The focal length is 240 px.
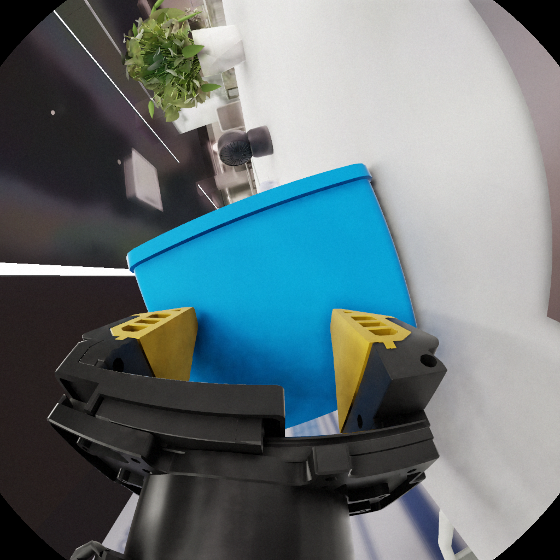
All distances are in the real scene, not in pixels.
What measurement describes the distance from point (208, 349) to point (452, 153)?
0.163 metres

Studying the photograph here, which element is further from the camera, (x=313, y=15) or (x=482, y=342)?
(x=313, y=15)

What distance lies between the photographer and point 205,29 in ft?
1.239

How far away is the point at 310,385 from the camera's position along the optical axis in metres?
0.139

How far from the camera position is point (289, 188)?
0.139 meters

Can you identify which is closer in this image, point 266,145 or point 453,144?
point 453,144

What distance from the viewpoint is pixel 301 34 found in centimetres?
14.2

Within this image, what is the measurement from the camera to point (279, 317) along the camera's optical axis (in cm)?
13.9

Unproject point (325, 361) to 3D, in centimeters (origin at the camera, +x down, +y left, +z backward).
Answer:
(4.9, -2.7, -13.9)

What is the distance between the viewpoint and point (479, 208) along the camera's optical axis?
70 millimetres

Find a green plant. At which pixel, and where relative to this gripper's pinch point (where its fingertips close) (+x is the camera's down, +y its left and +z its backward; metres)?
[208, 51], offset (-0.595, 0.169, -0.261)

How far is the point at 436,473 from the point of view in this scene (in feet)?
0.422

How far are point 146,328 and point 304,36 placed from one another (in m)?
0.256

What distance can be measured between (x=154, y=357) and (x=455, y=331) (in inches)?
5.68

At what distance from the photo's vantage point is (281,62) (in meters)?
0.226

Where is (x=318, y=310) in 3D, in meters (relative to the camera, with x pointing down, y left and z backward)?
(0.018, -0.022, -0.140)

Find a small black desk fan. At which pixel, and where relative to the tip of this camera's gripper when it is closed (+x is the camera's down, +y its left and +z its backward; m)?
[229, 142], offset (-0.351, 0.110, -0.371)

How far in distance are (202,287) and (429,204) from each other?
13.4 centimetres
